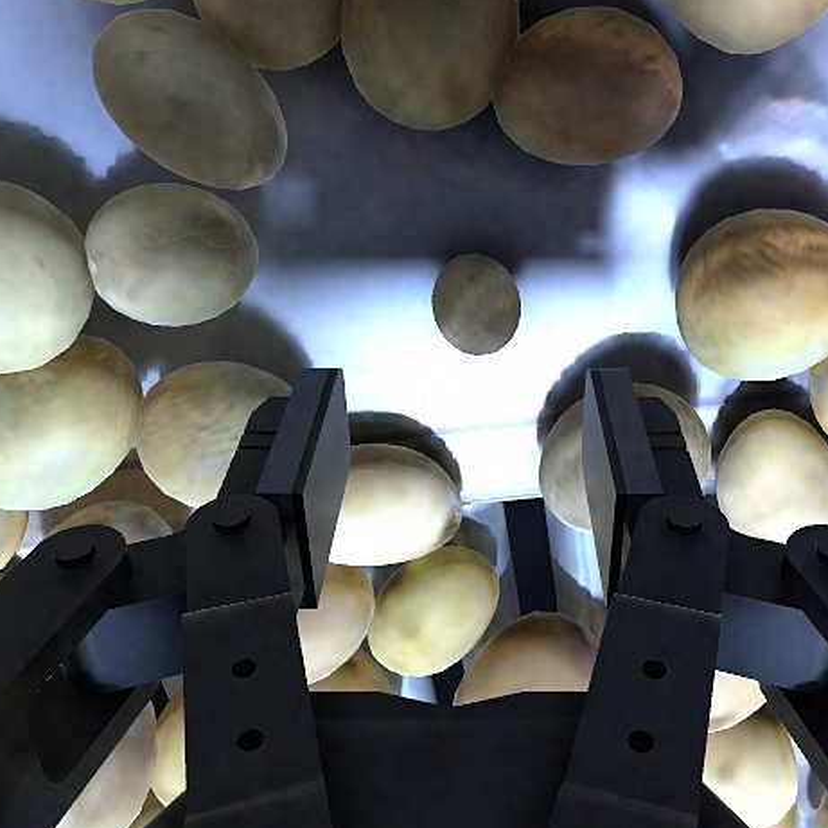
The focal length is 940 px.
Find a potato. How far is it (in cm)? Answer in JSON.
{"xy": [469, 286], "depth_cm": 20.3}
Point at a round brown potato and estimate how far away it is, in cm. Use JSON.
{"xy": [618, 69], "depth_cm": 17.0}
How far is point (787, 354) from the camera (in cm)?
19.5
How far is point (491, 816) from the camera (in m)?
0.089
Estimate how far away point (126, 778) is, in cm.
22.8
